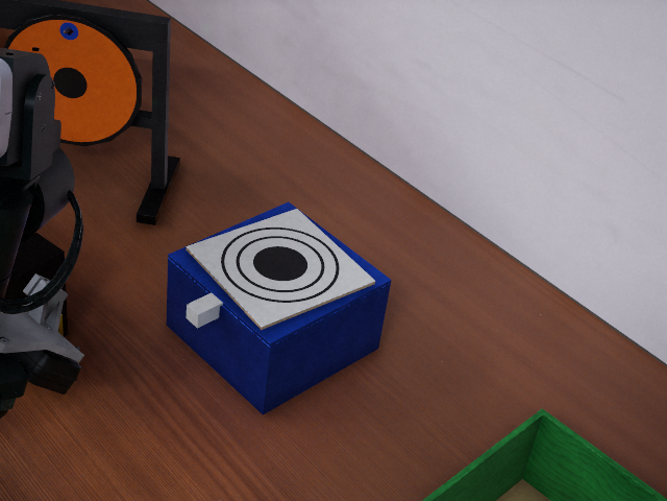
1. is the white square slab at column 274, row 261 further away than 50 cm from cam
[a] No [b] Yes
[b]
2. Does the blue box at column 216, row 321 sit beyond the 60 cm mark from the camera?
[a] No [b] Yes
[b]
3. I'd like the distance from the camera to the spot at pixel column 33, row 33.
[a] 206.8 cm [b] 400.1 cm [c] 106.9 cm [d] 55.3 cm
[c]
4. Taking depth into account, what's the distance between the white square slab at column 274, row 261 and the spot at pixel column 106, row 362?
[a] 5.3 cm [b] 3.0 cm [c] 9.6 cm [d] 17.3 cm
[d]
